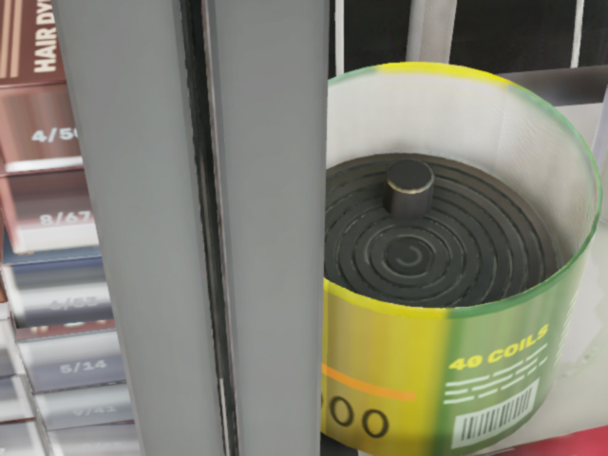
> Give me the depth of the spot at pixel [294, 54]. Answer in millimetres.
245 mm
> Estimate the distance between the camera and the stacked dye box at [69, 354]. Answer in millimetres.
425 mm
> Compute the norm of the vector from the spot at pixel [284, 23] to the stacked dye box at [69, 354]. Answer in millimetres.
222 mm
> The spot at pixel [292, 316] vs the spot at pixel [40, 134], which is nearer the lens?
The spot at pixel [292, 316]
> What's the camera's distance to the spot at pixel [284, 23]? Answer in millimetres.
238 mm
> Is the spot at pixel [270, 127] farther from the camera than the spot at pixel [203, 97], or is it the other way around?
The spot at pixel [203, 97]
> So how far away from us is the spot at pixel [245, 146] in this picture? Answer in millimetres.
262 mm
